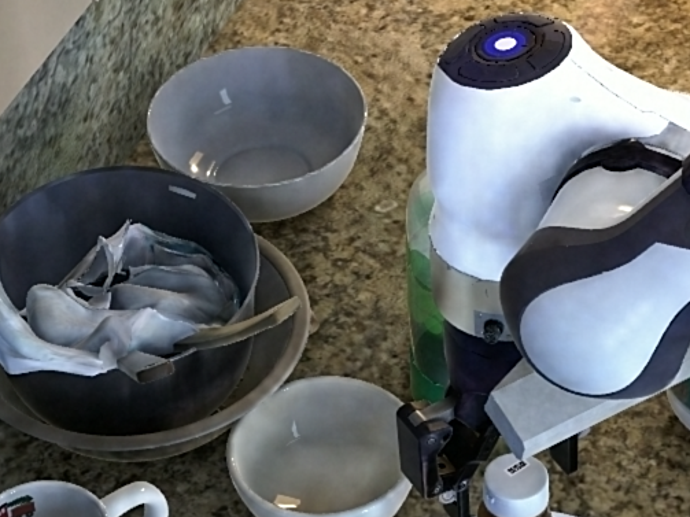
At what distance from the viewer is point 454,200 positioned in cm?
133.1

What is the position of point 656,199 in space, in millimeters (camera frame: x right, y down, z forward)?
(147, -28, 1190)

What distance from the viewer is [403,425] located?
1.449 meters

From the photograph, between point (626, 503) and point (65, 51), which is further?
point (65, 51)

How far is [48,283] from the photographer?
1.806 metres

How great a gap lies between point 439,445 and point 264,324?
18.0cm

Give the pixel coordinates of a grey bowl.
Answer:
[207, 113]

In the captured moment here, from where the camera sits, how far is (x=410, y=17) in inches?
83.14

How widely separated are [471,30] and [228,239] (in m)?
0.486

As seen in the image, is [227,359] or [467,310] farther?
[227,359]

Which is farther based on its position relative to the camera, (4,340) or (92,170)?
(92,170)

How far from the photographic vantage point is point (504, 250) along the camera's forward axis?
1.345m

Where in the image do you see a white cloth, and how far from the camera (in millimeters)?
[184, 274], 1750 millimeters

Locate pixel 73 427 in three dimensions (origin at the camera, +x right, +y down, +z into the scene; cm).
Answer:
(-18.4, 11.4, 169.9)

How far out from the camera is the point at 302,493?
170.9cm

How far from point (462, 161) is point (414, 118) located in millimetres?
708

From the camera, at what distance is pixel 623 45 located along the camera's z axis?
2.069 metres

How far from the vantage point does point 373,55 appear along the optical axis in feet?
6.811

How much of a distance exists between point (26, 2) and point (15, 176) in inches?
28.05
